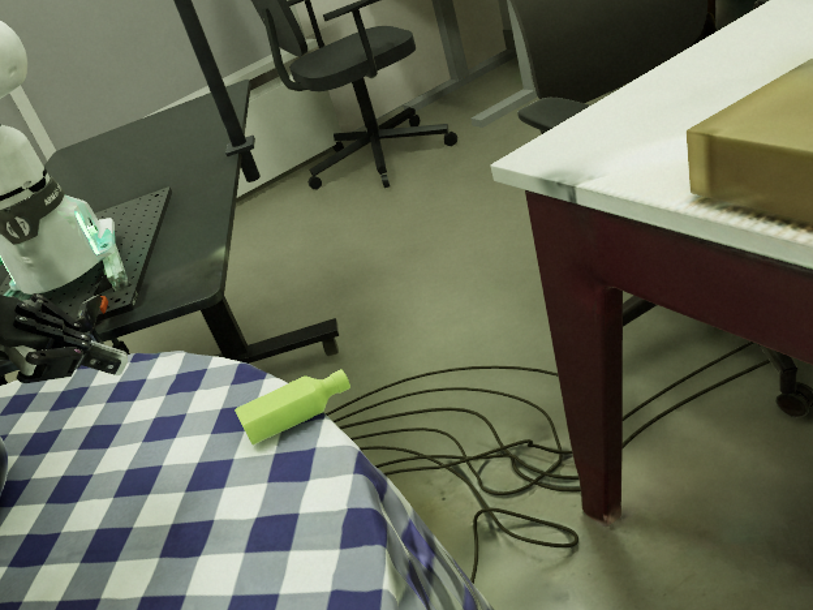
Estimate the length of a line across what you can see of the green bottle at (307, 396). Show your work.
True span ≈ 11.8 cm
Edge pixels: (243, 427), (347, 378)
Span in pixels = √((347 − 243)² + (427 − 378)²) = 115 px
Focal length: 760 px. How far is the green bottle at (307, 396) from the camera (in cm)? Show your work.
Distance = focal length × true span / span in pixels = 760 × 11.8 / 115 = 78.0 cm
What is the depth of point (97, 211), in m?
1.559
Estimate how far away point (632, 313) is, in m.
1.678
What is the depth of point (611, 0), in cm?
162.7
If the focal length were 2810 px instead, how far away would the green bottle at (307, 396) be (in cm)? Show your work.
Distance = focal length × true span / span in pixels = 2810 × 11.8 / 115 = 288.3 cm
